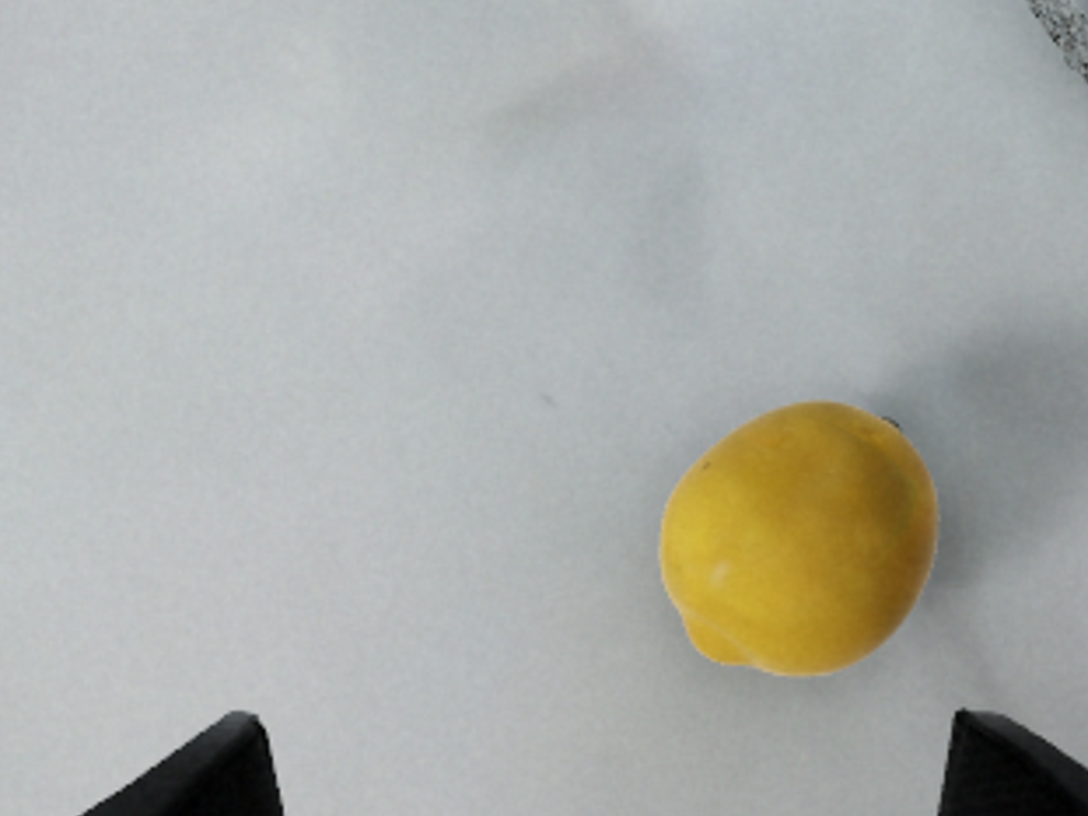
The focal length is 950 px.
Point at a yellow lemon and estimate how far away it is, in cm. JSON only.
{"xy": [739, 565], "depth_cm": 18.5}
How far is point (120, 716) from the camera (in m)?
0.24
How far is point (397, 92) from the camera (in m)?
0.28
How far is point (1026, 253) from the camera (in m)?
0.26
